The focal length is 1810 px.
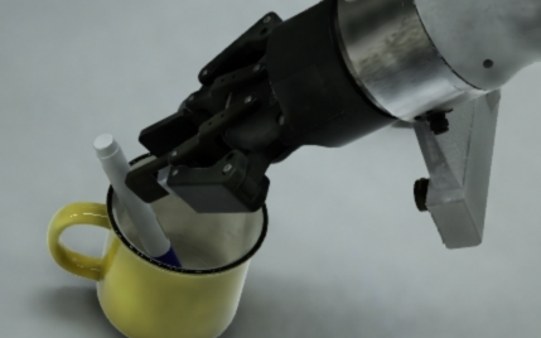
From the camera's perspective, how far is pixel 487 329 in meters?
1.17

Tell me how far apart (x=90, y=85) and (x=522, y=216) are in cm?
31.0

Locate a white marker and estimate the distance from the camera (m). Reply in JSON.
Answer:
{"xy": [138, 218], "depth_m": 1.069}

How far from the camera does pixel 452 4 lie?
0.88m

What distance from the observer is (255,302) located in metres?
1.14

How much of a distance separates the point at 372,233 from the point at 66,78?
236 millimetres

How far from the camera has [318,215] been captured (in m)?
1.20

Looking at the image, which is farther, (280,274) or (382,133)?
(382,133)

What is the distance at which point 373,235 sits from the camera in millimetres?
1199

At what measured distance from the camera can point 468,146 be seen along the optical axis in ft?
3.15

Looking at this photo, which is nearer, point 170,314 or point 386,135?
point 170,314

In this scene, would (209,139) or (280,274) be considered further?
(280,274)

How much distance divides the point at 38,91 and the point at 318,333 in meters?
0.26

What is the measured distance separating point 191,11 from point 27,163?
195mm

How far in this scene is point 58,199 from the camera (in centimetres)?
116.6

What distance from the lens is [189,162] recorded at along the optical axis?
3.265 feet

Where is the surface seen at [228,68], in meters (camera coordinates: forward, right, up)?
(1.045, -0.024, 0.058)

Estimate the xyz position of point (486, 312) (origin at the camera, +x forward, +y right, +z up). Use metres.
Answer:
(1.174, 0.140, -0.093)
